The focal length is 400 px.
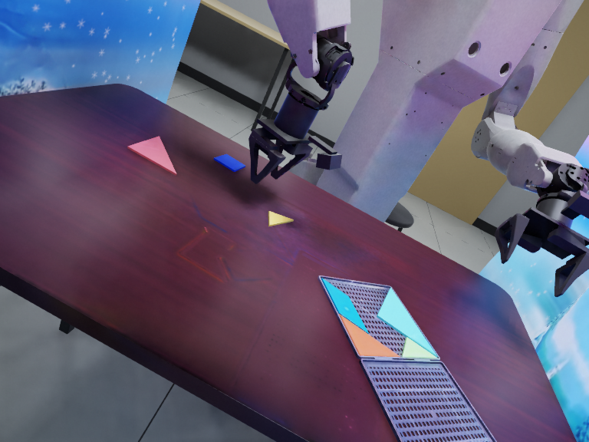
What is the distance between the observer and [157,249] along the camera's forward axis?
0.50m

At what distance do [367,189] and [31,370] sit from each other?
0.99 metres

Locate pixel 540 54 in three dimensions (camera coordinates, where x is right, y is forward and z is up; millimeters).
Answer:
(607, 992, 410)

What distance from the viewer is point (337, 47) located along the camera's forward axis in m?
0.59

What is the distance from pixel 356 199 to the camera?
1021 millimetres

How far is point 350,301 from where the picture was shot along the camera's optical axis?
0.58 m

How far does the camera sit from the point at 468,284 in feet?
2.72

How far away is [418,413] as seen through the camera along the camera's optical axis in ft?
1.51

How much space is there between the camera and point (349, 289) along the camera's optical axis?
61.2 cm

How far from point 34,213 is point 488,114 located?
1.11m

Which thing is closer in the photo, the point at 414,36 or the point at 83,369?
the point at 414,36

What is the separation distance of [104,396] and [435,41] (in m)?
1.19

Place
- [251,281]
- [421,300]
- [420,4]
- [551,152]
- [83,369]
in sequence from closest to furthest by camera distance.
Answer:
[251,281], [421,300], [551,152], [420,4], [83,369]

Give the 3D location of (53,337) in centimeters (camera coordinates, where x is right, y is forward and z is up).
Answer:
(-68.9, 114.7, -33.2)

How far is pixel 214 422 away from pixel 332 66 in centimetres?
101.9

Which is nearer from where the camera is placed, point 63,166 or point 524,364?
point 63,166

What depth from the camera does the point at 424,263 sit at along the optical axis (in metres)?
0.82
